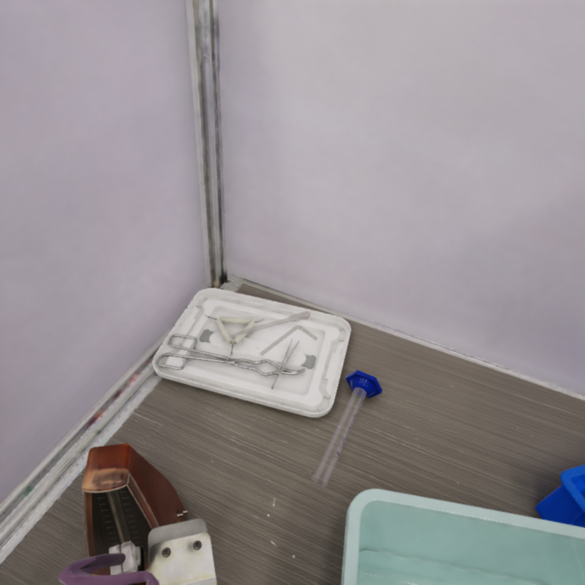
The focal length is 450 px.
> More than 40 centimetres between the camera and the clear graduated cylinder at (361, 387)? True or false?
true
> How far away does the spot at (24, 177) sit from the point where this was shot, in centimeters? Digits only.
48.2
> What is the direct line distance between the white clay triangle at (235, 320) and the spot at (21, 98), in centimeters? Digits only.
45.1
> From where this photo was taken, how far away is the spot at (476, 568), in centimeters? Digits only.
48.4
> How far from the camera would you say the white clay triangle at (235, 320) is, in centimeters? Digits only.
78.9
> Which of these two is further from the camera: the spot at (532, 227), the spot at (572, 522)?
spot at (532, 227)
